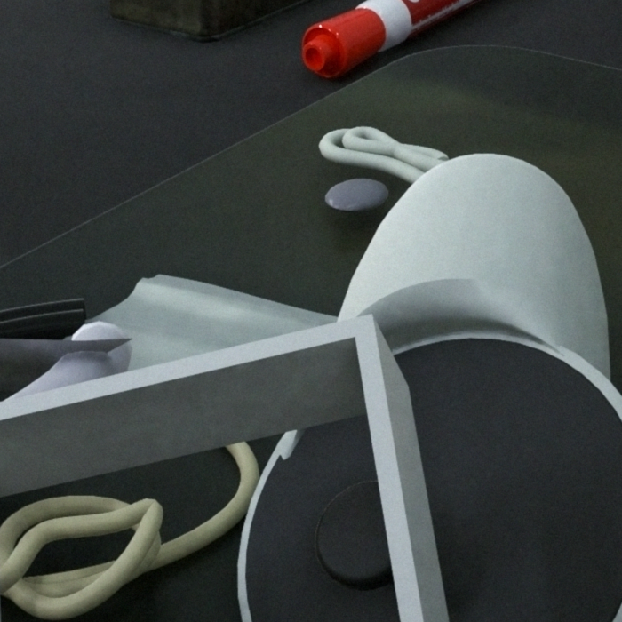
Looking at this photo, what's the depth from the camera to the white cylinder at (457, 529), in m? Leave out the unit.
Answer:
0.233
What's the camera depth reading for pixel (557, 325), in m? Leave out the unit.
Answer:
0.242
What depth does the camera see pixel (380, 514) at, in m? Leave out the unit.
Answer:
0.222
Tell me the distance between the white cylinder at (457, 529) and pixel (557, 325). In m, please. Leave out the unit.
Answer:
0.029
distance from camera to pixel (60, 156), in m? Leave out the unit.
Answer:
0.563
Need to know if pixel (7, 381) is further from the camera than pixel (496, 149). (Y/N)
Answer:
N
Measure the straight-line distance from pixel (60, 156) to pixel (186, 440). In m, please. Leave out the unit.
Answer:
0.359
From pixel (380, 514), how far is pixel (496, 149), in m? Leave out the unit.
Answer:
0.175
